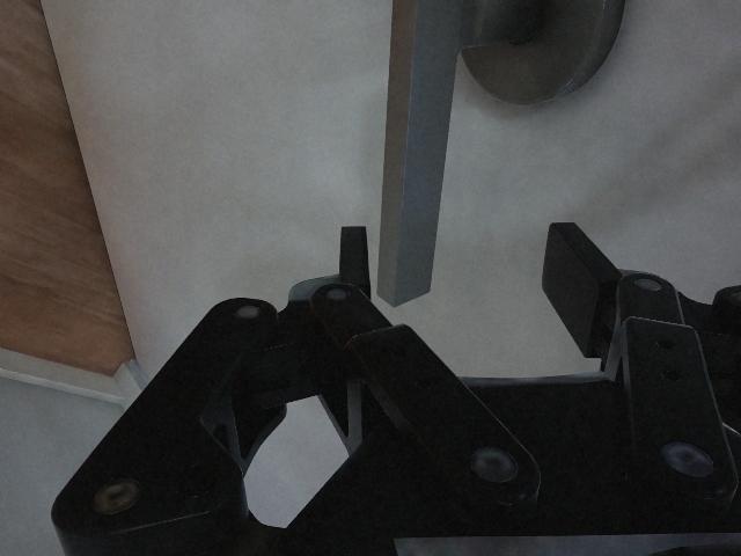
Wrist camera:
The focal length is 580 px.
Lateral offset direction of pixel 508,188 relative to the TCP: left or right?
Right.
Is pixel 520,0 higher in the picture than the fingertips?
Yes.
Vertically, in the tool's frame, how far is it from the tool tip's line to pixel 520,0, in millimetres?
66 mm up.
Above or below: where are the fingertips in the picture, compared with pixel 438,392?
Above.
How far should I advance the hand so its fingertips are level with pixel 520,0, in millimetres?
50 mm.
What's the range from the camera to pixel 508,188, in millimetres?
248 mm.
